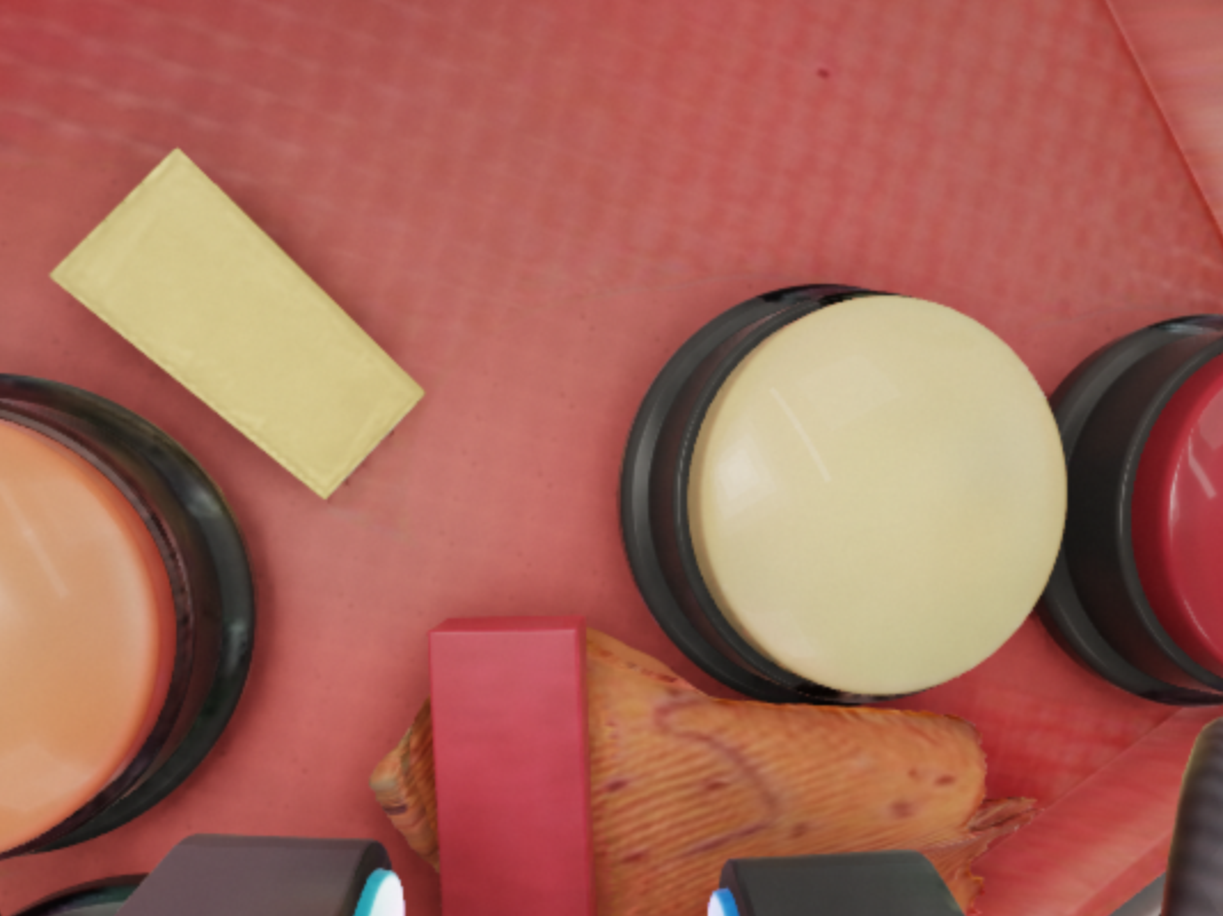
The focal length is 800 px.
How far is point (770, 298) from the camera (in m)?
0.16
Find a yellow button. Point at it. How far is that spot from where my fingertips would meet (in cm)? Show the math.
Where the fingertips would meet: pixel (554, 876), depth: about 12.0 cm
Yellow button: pixel (802, 482), depth: about 13.3 cm
Forward = object depth - fingertip depth = 13.3 - 12.0 = 1.3 cm
Right of the fingertips: about 4.1 cm
Down from the fingertips: about -6.0 cm
Distance = sqrt(forward^2 + right^2 + down^2) = sqrt(1.3^2 + 4.1^2 + (-6.0)^2) = 7.4 cm
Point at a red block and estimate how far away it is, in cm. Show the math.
Location: (502, 786)
Opposite edges: (440, 861), (592, 855)
Apparent size = sqrt((592 - 440)^2 + (861 - 855)^2) = 152 px
Actual size: about 2.9 cm
Depth = focal length * actual size / apparent size = 800 * 2.9 / 152 = 15.3 cm
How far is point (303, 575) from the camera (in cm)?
16.1
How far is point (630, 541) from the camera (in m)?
0.16
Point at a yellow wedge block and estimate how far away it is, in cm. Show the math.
Location: (179, 253)
Opposite edges: (188, 386), (301, 270)
Apparent size = sqrt((301 - 188)^2 + (386 - 270)^2) = 162 px
Actual size: about 2.9 cm
Depth = focal length * actual size / apparent size = 800 * 2.9 / 162 = 14.3 cm
